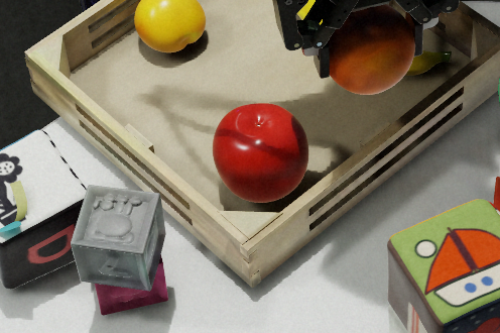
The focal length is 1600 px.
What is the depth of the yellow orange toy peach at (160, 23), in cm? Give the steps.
Physical size ≈ 5.8 cm
Endpoints: (140, 36), (197, 2)
Apparent size = √((197 - 140)² + (36 - 2)²) = 66 px
Distance = focal length × physical size / apparent size = 1600 × 5.8 / 66 = 140.6 cm
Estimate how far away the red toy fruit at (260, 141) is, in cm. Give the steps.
Physical size ≈ 7.9 cm
Endpoints: (260, 102), (260, 202)
Apparent size = 202 - 102 = 100 px
Distance = focal length × physical size / apparent size = 1600 × 7.9 / 100 = 126.4 cm
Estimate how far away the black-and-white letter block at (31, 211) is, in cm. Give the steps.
Physical size ≈ 10.5 cm
Endpoints: (0, 149), (59, 268)
Apparent size = √((59 - 0)² + (268 - 149)²) = 133 px
Distance = focal length × physical size / apparent size = 1600 × 10.5 / 133 = 126.3 cm
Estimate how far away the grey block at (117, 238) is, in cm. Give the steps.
Physical size ≈ 7.4 cm
Endpoints: (111, 285), (125, 188)
Apparent size = √((125 - 111)² + (285 - 188)²) = 98 px
Distance = focal length × physical size / apparent size = 1600 × 7.4 / 98 = 120.8 cm
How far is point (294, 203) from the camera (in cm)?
123.2
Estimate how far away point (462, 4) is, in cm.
134.9
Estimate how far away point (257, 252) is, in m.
1.219
